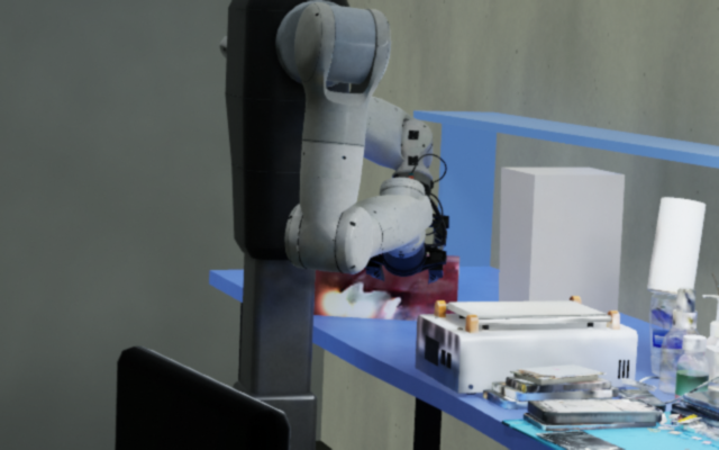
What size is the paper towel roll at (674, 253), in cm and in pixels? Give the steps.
True size ≈ 14.8 cm
Opposite edges: (669, 293), (683, 199)
Size in pixels = sqrt((683 - 669)^2 + (293 - 199)^2) = 95 px
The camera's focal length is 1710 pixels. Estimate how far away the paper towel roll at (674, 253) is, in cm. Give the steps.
Depth = focal length * true size / size in pixels = 1710 * 14.8 / 95 = 266.4 cm
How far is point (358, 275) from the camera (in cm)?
311.3
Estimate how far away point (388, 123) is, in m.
3.267
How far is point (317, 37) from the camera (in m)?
2.455
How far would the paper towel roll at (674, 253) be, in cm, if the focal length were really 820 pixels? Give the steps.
Depth = focal length * true size / size in pixels = 820 * 14.8 / 95 = 127.7 cm
